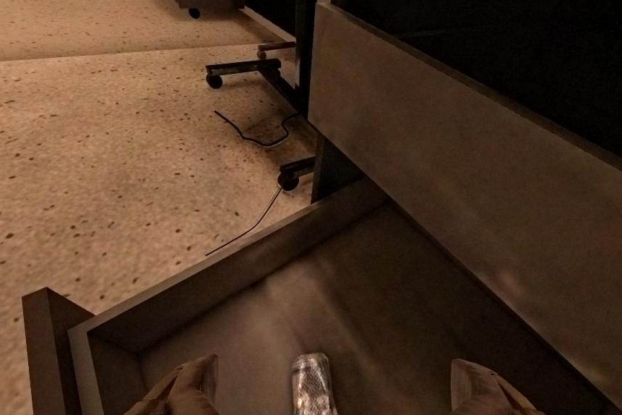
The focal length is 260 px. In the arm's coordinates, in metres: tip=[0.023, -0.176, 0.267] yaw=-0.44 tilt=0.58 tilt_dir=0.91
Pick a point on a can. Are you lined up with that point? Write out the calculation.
Can: pixel (317, 390)
Where the gripper would land: (307, 408)
Offset right in the image ≈ 0.011 m
Offset up in the image ≈ 0.017 m
Image right, in the arm's axes = (cos(yaw), sin(yaw)) = (cos(-0.44), sin(-0.44)) = (0.905, -0.426)
Image up, in the arm's axes = (-sin(yaw), cos(yaw)) = (0.426, 0.905)
Move = offset right × image right + offset up × image up = 0.011 × (0.905, -0.426) + 0.017 × (0.426, 0.905) = (0.017, 0.011) m
Target = tip + move = (0.023, -0.176) + (0.017, 0.011) = (0.040, -0.165) m
Distance to move = √(0.017² + 0.011²) = 0.02025 m
Lined up (within 0.02 m)? 0.02025 ≥ 0.02, so no
